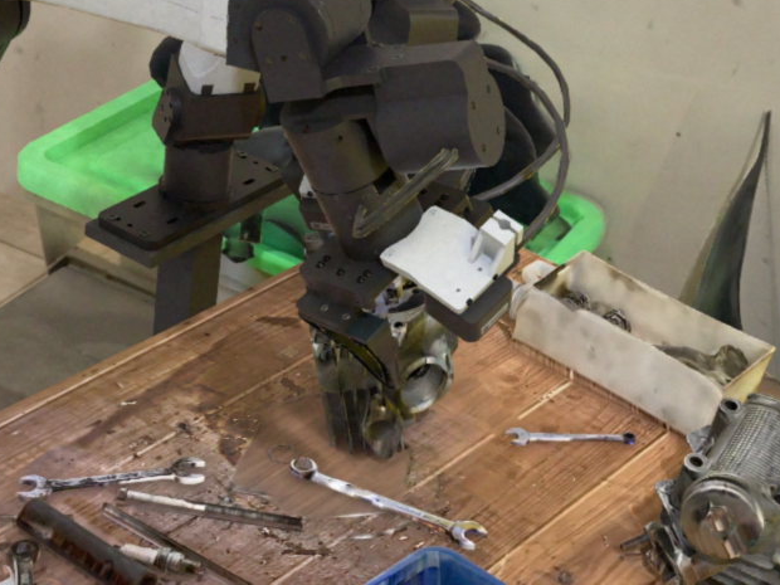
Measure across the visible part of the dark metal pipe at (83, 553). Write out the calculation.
Physical size ~ 2.6 cm
Edges: (75, 566), (96, 534)
Size in the image = sqrt((96 - 75)**2 + (566 - 534)**2) = 38 px
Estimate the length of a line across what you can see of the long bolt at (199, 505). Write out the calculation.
Physical size ~ 13.6 cm
Edges: (117, 492), (300, 523)
Size in the image = sqrt((300 - 117)**2 + (523 - 492)**2) = 186 px
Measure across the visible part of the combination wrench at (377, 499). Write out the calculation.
Physical size ~ 14.7 cm
Edges: (289, 466), (467, 534)
Size in the image = sqrt((467 - 289)**2 + (534 - 466)**2) = 191 px
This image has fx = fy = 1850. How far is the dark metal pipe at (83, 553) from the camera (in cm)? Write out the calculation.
Depth = focal length * physical size / size in the image = 1850 * 2.6 / 38 = 126.6 cm
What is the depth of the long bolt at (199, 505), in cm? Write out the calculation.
Depth = focal length * physical size / size in the image = 1850 * 13.6 / 186 = 135.3 cm
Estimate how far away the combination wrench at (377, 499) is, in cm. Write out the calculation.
Depth = focal length * physical size / size in the image = 1850 * 14.7 / 191 = 142.4 cm
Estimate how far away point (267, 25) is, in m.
1.056
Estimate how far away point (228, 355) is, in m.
1.545
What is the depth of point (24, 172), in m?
2.493
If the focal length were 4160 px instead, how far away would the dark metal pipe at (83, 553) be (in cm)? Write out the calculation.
Depth = focal length * physical size / size in the image = 4160 * 2.6 / 38 = 284.6 cm
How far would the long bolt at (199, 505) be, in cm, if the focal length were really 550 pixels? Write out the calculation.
Depth = focal length * physical size / size in the image = 550 * 13.6 / 186 = 40.2 cm
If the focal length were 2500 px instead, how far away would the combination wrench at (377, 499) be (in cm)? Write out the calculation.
Depth = focal length * physical size / size in the image = 2500 * 14.7 / 191 = 192.4 cm
